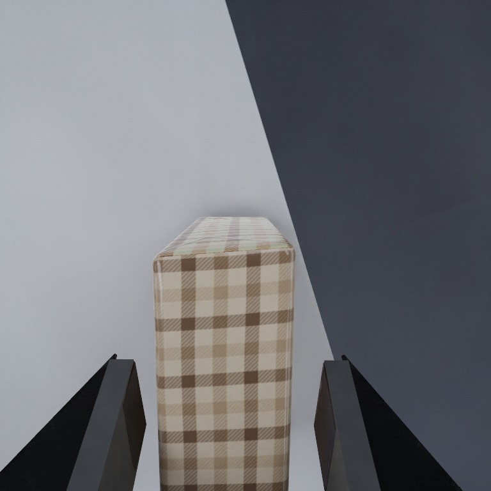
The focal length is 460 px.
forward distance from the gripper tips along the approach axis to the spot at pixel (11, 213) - 9.1 centimetres
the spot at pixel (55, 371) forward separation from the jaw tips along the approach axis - 6.0 centimetres
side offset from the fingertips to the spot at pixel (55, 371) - Left by 8.2 centimetres
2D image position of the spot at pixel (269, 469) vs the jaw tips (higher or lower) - Lower
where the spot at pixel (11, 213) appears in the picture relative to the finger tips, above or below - Above
